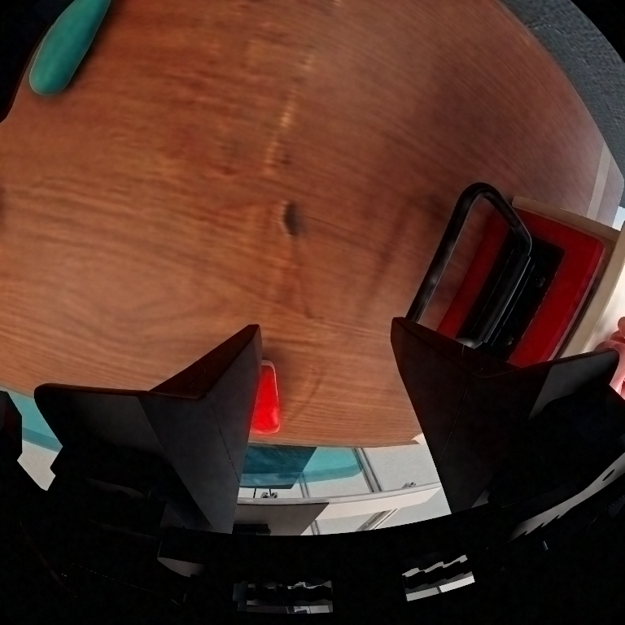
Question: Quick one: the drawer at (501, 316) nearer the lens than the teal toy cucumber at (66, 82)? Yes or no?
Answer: No

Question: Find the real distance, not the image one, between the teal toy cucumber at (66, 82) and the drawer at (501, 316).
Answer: About 268 millimetres

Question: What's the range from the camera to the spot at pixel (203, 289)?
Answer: About 154 millimetres

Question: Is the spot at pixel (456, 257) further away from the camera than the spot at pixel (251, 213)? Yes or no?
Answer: Yes

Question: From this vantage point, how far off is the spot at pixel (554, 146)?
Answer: About 156 millimetres

